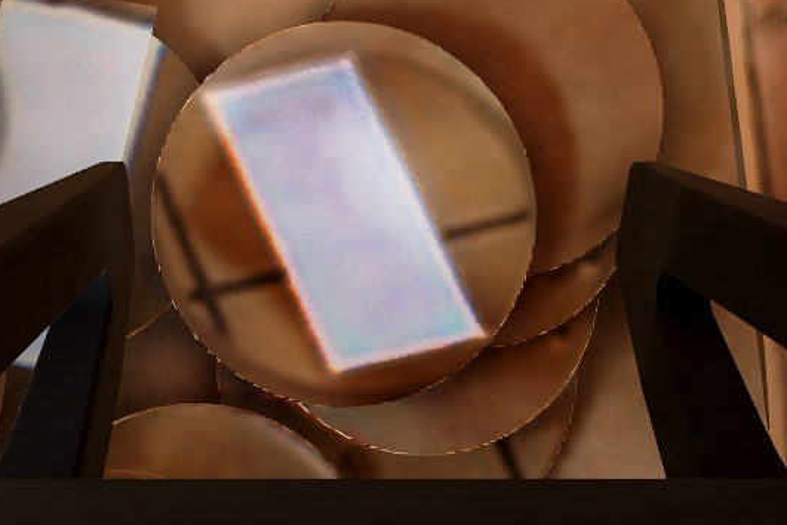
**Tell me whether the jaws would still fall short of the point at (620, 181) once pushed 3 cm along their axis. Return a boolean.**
False

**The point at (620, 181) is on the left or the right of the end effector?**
Right.

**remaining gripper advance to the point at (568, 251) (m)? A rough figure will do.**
The point at (568, 251) is 0.01 m ahead.

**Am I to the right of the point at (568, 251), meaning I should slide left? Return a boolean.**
False

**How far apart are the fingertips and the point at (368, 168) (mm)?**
About 12 mm from the point at (368, 168).

